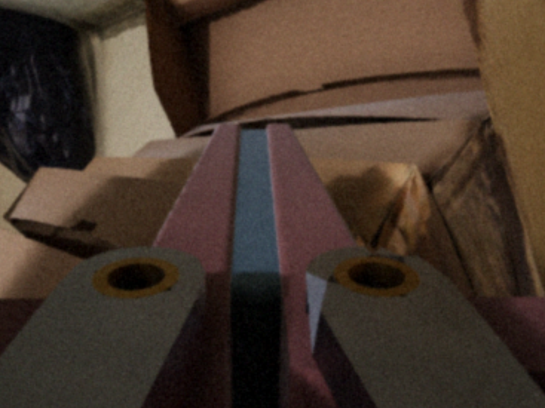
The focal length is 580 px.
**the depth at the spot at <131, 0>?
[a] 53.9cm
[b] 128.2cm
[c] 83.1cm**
a

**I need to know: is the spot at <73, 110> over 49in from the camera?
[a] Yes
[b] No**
b

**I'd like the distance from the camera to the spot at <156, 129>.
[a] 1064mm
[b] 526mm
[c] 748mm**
b

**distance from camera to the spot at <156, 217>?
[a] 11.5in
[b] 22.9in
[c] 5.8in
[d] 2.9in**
c

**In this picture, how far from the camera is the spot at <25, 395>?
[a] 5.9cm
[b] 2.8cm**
b

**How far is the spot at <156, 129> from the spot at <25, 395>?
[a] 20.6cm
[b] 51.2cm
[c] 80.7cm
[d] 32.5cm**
b

